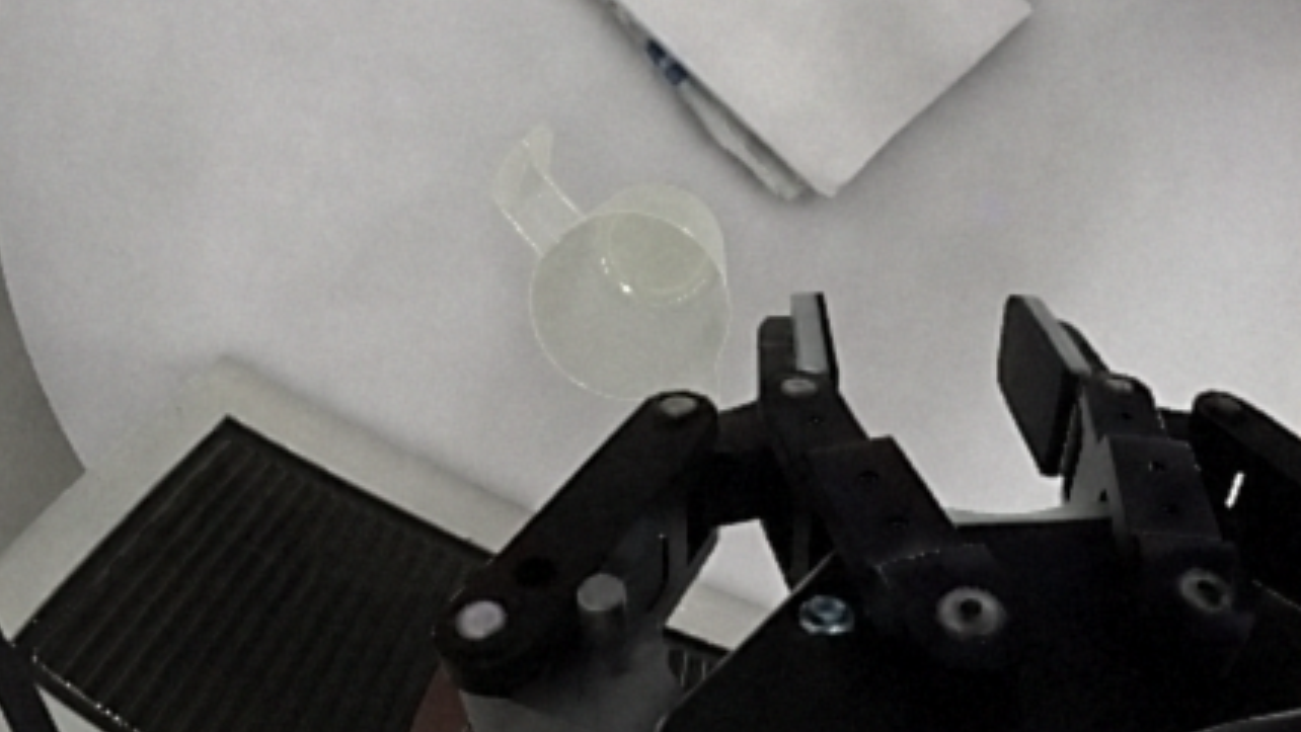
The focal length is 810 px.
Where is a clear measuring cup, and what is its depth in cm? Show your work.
Pixel: (630, 326)
Edges: (565, 373), (656, 182)
Apparent span = √((656 - 565)² + (373 - 182)²) = 212 px
True span ≈ 9.4 cm
Depth = focal length × true span / apparent span = 810 × 9.4 / 212 = 35.9 cm
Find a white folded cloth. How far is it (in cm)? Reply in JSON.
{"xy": [828, 16], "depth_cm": 33.3}
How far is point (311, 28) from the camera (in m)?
0.351
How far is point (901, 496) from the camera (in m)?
0.091
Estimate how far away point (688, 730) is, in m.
0.067
